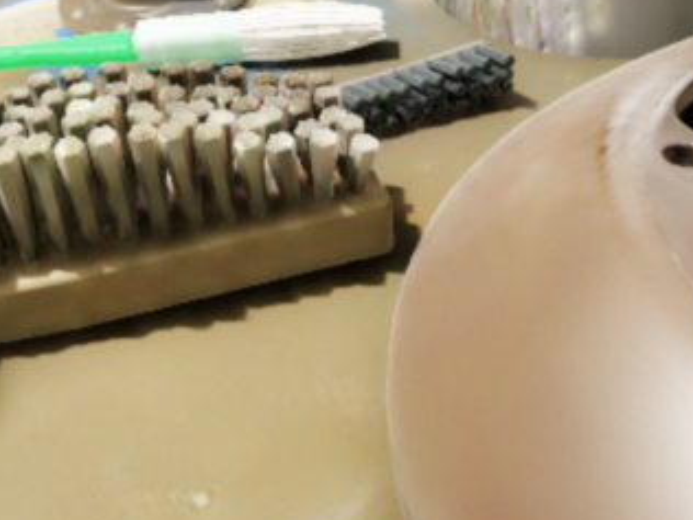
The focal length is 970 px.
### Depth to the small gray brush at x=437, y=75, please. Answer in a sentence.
The small gray brush at x=437, y=75 has a depth from the camera of 19.9 centimetres.

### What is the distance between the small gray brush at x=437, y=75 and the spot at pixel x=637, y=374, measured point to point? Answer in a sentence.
The 3D distance between the small gray brush at x=437, y=75 and the spot at pixel x=637, y=374 comes to 11.1 centimetres.

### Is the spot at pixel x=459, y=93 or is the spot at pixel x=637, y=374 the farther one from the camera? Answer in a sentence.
Between the spot at pixel x=459, y=93 and the spot at pixel x=637, y=374, the greater distance from the camera belongs to the spot at pixel x=459, y=93.

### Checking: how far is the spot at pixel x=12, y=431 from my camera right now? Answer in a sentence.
From the look of it, the spot at pixel x=12, y=431 is 14.4 centimetres from the camera.

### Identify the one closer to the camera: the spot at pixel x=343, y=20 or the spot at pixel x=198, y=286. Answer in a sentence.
Between the spot at pixel x=343, y=20 and the spot at pixel x=198, y=286, the one that comes first in depth is the spot at pixel x=198, y=286.

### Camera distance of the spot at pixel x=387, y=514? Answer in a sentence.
In camera coordinates, the spot at pixel x=387, y=514 has a depth of 13.2 centimetres.

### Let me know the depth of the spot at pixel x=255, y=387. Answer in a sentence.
The scene depth at the spot at pixel x=255, y=387 is 14.9 centimetres.

